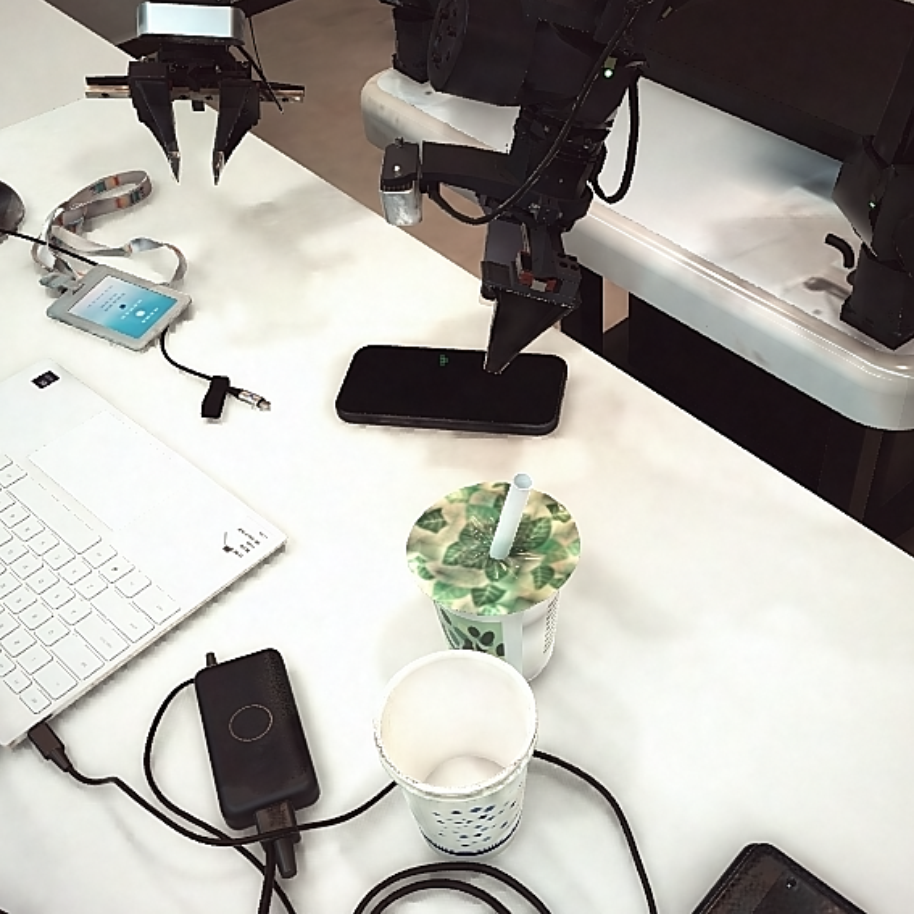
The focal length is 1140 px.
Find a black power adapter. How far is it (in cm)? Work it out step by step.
Location: (268, 763)
Edge pixels: (208, 748), (302, 728)
Size in pixels = sqrt((302 - 208)^2 + (748 - 728)^2) = 96 px
Physical size: about 5.2 cm
Distance from the camera = focal length * physical size / size in pixels = 1140 * 5.2 / 96 = 61.8 cm
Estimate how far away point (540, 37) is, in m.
0.63
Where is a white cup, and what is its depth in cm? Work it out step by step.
Location: (476, 718)
Edge pixels: (430, 847), (471, 651)
Size in pixels = sqrt((471 - 430)^2 + (847 - 651)^2) = 200 px
Physical size: about 10.6 cm
Distance from the camera = focal length * physical size / size in pixels = 1140 * 10.6 / 200 = 60.4 cm
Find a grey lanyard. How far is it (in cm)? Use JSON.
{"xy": [62, 229], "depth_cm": 102.0}
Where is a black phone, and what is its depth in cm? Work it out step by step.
Location: (403, 378)
Edge pixels: (343, 382), (564, 396)
Size in pixels = sqrt((564 - 343)^2 + (396 - 382)^2) = 221 px
Physical size: about 16.5 cm
Distance from the camera = focal length * physical size / size in pixels = 1140 * 16.5 / 221 = 85.1 cm
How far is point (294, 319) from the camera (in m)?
0.93
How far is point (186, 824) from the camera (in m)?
0.61
